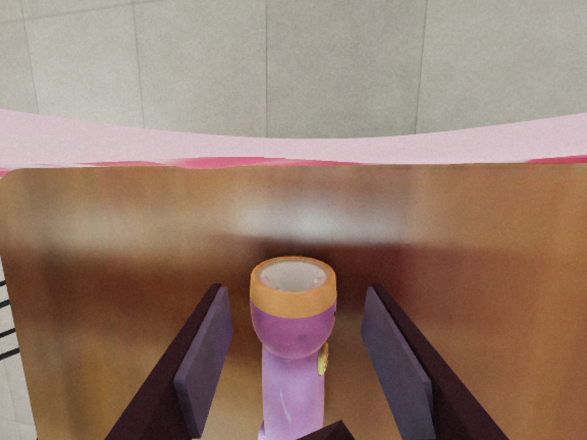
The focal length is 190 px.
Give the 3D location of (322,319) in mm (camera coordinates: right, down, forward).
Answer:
(12, 44, 84)

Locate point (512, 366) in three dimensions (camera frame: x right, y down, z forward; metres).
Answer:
(0.130, 0.087, 0.119)

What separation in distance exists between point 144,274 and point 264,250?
0.095m

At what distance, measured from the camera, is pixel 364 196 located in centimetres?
11.4

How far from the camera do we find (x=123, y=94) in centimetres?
87.9

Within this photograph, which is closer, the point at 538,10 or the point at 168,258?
the point at 168,258

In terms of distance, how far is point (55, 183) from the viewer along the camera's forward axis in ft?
0.447

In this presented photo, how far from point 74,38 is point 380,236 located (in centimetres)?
157.9

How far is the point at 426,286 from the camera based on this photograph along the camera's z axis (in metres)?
0.118

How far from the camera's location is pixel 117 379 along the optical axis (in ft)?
0.506

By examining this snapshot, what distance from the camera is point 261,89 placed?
31.97 inches

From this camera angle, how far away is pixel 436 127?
2.507ft

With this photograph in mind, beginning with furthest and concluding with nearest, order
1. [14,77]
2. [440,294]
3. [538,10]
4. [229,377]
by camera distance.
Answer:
[14,77], [538,10], [229,377], [440,294]

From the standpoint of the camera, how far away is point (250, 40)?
31.15 inches

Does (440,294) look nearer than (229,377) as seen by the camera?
Yes

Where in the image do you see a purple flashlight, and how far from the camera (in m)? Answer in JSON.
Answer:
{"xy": [288, 326], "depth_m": 0.080}

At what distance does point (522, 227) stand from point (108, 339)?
0.292m

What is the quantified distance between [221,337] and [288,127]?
2.840 ft
